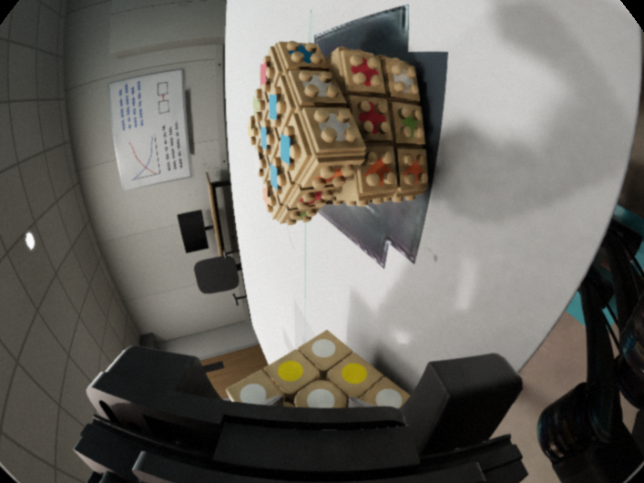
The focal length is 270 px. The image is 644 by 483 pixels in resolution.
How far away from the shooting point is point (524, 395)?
69.5 centimetres

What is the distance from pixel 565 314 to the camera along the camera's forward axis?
0.564 m

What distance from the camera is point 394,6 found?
97mm

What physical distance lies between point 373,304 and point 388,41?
0.540 ft

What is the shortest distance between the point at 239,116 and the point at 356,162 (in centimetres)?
48.8

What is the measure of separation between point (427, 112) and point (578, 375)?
0.993 meters

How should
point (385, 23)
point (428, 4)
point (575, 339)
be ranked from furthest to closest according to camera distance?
point (575, 339) → point (385, 23) → point (428, 4)

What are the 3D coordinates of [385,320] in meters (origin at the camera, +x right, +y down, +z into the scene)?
(0.043, 0.052, 0.170)

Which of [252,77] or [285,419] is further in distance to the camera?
[252,77]

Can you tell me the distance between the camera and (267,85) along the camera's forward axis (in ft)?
0.306

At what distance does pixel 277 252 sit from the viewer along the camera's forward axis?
1.293 ft

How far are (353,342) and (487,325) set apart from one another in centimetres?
14.1

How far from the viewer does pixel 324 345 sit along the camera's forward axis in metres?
0.185

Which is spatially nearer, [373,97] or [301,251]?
[373,97]

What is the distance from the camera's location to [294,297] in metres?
0.359

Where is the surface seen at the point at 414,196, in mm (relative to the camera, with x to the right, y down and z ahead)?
(41, -20, 114)

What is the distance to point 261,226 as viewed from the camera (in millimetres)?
457

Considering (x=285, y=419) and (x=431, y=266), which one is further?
(x=431, y=266)

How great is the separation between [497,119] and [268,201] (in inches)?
3.96

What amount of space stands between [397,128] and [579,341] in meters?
0.930

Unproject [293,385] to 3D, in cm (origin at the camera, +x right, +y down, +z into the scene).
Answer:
(-1.8, 9.2, 15.4)

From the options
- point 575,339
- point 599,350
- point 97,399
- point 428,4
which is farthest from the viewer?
point 575,339

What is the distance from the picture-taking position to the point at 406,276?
0.472ft
